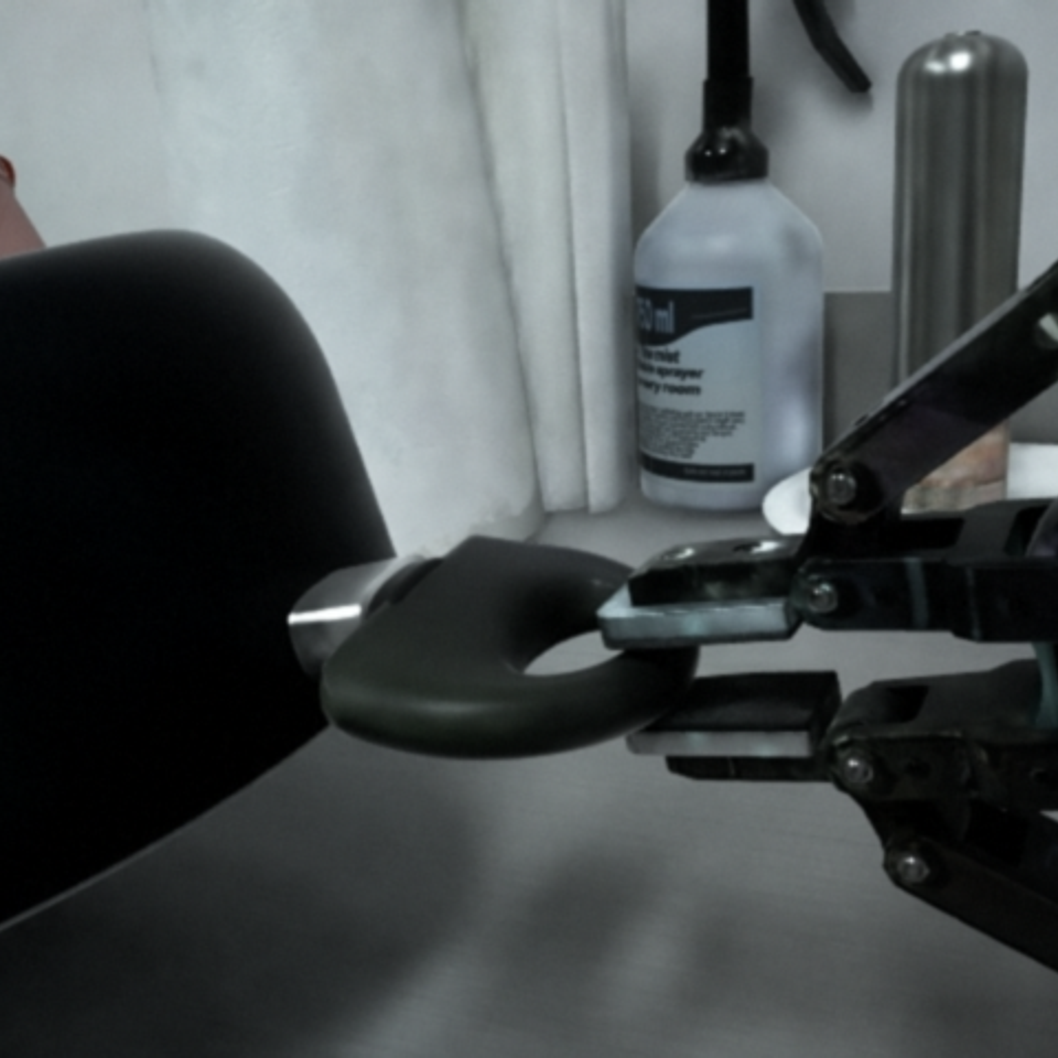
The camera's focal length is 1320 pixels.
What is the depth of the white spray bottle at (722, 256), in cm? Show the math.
Real size ≈ 9.3 cm
Edge pixels: (634, 256), (823, 256)
Size in pixels = 823 − 634 = 189 px
Distance = focal length × real size ÷ size in pixels = 1320 × 9.3 ÷ 189 = 65.0 cm
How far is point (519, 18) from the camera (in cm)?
62.7
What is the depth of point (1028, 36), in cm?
66.5
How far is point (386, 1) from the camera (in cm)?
55.7
